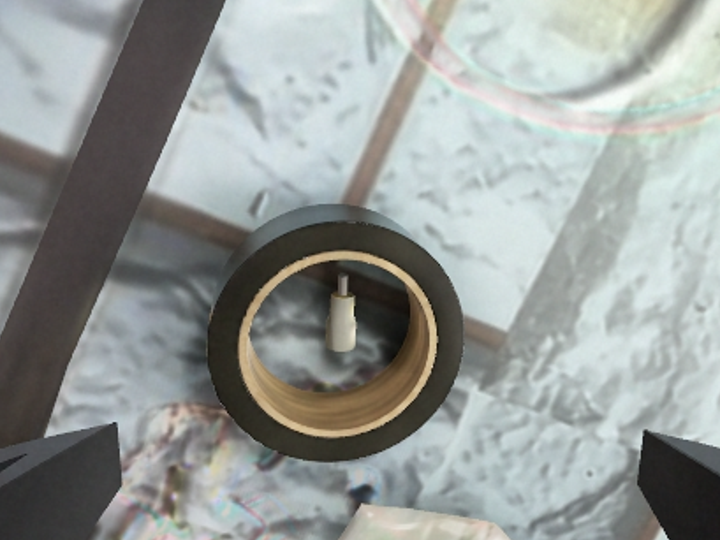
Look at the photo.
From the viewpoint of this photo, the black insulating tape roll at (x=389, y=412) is 16.2 centimeters away.
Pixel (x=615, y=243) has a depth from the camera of 18.1 centimeters.
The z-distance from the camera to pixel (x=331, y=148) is 16.3 centimeters.
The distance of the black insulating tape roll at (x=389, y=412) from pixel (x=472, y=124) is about 7.0 centimeters.
